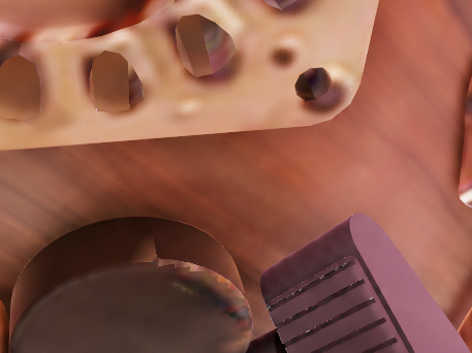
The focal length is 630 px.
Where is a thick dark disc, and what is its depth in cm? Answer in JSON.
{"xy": [153, 286], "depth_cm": 11.2}
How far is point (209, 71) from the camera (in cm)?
7.8
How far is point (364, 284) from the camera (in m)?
0.105
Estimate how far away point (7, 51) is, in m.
0.072
